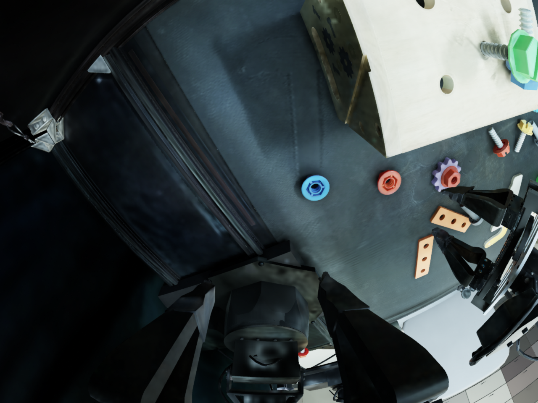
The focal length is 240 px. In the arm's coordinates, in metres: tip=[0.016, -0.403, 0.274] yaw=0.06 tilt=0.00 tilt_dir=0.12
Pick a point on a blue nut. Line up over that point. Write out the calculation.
Blue nut: pixel (321, 191)
Spot straight below the gripper: (268, 159)
Error right in the picture ≈ 0.065 m
Error up in the picture ≈ -0.038 m
Picture right, in the arm's axes = (cos(yaw), sin(yaw)) = (cos(0.06), sin(0.06)) = (0.998, 0.060)
Picture up, in the arm's axes = (-sin(yaw), cos(yaw)) = (-0.060, 0.998)
Move = error right × picture right + error up × picture up = 0.065 × (0.998, 0.060) + (-0.038) × (-0.060, 0.998) = (0.067, -0.034) m
Goal = tip + move = (0.016, -0.403) + (0.067, -0.034) = (0.083, -0.437) m
Length of the move = √(0.067² + (-0.034)²) = 0.075 m
Already lined up (within 0.02 m)? 0.075 ≥ 0.02, so no
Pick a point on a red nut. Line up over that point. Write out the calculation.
Red nut: pixel (386, 190)
Spot straight below the gripper: (268, 159)
Error right in the picture ≈ 0.153 m
Error up in the picture ≈ -0.033 m
Picture right, in the arm's axes = (cos(yaw), sin(yaw)) = (cos(0.06), sin(0.06)) = (0.998, 0.060)
Picture up, in the arm's axes = (-sin(yaw), cos(yaw)) = (-0.060, 0.998)
Move = error right × picture right + error up × picture up = 0.153 × (0.998, 0.060) + (-0.033) × (-0.060, 0.998) = (0.155, -0.024) m
Goal = tip + move = (0.016, -0.403) + (0.155, -0.024) = (0.171, -0.427) m
Length of the move = √(0.155² + (-0.024)²) = 0.157 m
Already lined up (within 0.02 m)? 0.157 ≥ 0.02, so no
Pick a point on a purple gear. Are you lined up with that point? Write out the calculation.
Purple gear: pixel (443, 165)
Spot straight below the gripper: (268, 159)
Error right in the picture ≈ 0.244 m
Error up in the picture ≈ 0.006 m, after correcting for the viewing angle (in raw pixels, the point is below the landing spot)
Picture right, in the arm's axes = (cos(yaw), sin(yaw)) = (cos(0.06), sin(0.06)) = (0.998, 0.060)
Picture up, in the arm's axes = (-sin(yaw), cos(yaw)) = (-0.060, 0.998)
Move = error right × picture right + error up × picture up = 0.244 × (0.998, 0.060) + 0.006 × (-0.060, 0.998) = (0.243, 0.021) m
Goal = tip + move = (0.016, -0.403) + (0.243, 0.021) = (0.259, -0.382) m
Length of the move = √(0.243² + 0.021²) = 0.244 m
Lined up (within 0.02 m)? 0.244 ≥ 0.02, so no
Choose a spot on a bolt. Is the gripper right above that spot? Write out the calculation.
Bolt: pixel (502, 145)
Spot straight below the gripper: (268, 159)
Error right in the picture ≈ 0.359 m
Error up in the picture ≈ 0.055 m
Picture right, in the arm's axes = (cos(yaw), sin(yaw)) = (cos(0.06), sin(0.06)) = (0.998, 0.060)
Picture up, in the arm's axes = (-sin(yaw), cos(yaw)) = (-0.060, 0.998)
Move = error right × picture right + error up × picture up = 0.359 × (0.998, 0.060) + 0.055 × (-0.060, 0.998) = (0.355, 0.076) m
Goal = tip + move = (0.016, -0.403) + (0.355, 0.076) = (0.371, -0.327) m
Length of the move = √(0.355² + 0.076²) = 0.363 m
Lined up (within 0.02 m)? 0.363 ≥ 0.02, so no
